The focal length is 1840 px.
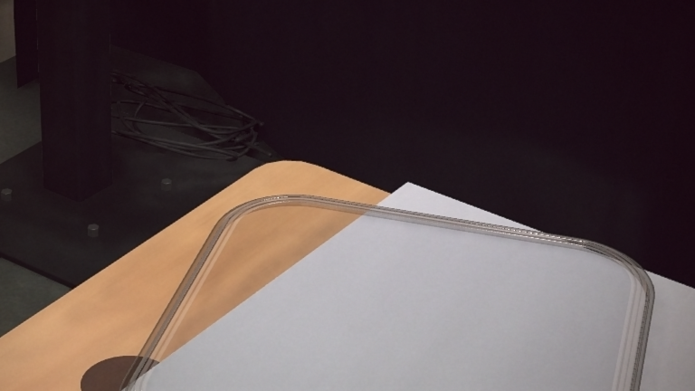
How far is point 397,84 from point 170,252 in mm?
1055

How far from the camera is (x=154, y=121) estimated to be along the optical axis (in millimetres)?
2360

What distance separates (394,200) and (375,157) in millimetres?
1065

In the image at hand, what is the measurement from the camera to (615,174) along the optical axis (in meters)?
2.000

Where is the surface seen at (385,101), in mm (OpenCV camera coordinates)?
(44, -109, 2135)

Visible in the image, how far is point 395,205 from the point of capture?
3.608 ft

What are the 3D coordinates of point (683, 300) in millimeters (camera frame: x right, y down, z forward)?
(188, 59, 1024)

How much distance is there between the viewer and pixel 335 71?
2.200 metres

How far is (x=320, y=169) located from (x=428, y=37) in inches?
34.65

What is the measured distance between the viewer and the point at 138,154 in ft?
7.638

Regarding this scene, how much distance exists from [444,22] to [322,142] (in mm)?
305

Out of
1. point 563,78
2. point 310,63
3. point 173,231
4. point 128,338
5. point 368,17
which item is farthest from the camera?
point 310,63

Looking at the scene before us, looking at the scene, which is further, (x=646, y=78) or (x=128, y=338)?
(x=646, y=78)

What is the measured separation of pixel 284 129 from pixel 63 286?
0.391m

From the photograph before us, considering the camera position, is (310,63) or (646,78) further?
(310,63)

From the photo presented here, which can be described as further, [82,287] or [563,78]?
[563,78]

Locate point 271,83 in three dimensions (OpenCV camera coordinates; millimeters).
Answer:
(-96, -142, 2327)

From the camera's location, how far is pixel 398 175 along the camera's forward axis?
2.147 metres

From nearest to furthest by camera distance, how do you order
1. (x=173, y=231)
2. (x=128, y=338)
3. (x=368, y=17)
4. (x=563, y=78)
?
(x=128, y=338)
(x=173, y=231)
(x=563, y=78)
(x=368, y=17)

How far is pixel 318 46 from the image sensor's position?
223.2 centimetres

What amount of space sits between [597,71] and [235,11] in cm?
59.5

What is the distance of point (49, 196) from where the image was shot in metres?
2.226

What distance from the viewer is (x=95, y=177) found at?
222.6 centimetres
